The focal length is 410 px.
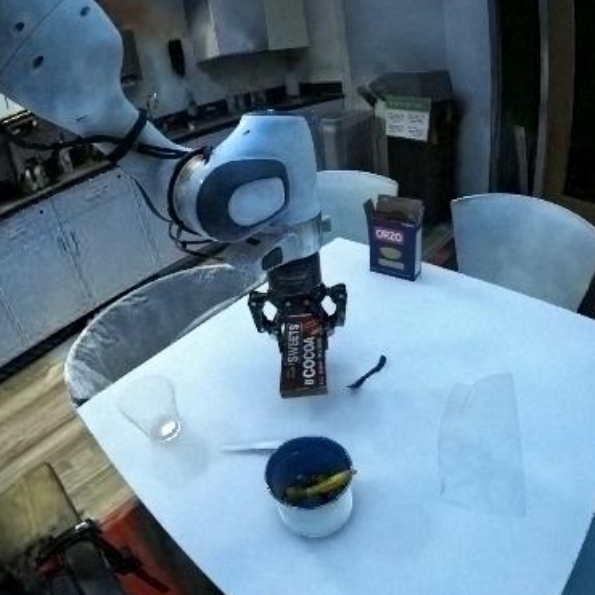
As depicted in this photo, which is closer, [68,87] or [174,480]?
[68,87]

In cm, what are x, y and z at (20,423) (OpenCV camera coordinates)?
(-132.9, 59.4, 156.0)

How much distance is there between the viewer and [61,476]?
1309 millimetres

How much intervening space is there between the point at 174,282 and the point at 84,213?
4.054 ft

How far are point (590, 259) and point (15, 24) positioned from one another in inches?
47.28

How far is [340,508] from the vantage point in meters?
0.404

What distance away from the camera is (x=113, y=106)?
359 millimetres

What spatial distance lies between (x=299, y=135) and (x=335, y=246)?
60.8 centimetres

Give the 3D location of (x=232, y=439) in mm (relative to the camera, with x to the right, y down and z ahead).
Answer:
(-96, 208, 565)

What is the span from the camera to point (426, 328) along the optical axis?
2.348 ft

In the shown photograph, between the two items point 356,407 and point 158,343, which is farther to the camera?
point 158,343

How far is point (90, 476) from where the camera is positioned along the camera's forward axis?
130.9 centimetres

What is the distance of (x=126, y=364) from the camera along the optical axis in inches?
39.34

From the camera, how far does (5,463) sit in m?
1.359

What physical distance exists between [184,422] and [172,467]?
0.086m

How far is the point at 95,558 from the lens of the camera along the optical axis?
1.188 feet
